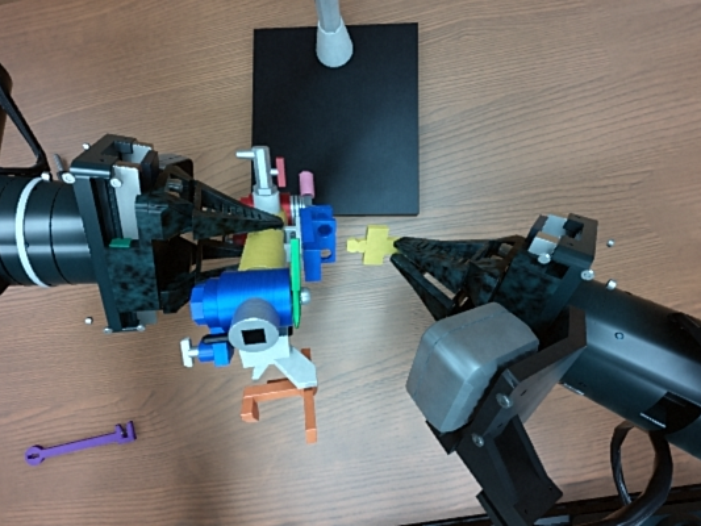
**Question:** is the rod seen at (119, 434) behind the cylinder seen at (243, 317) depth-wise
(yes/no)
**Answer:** Yes

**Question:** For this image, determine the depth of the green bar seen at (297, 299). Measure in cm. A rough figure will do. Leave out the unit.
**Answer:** 15

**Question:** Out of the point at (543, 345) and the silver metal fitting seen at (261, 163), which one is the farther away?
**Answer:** silver metal fitting seen at (261, 163)

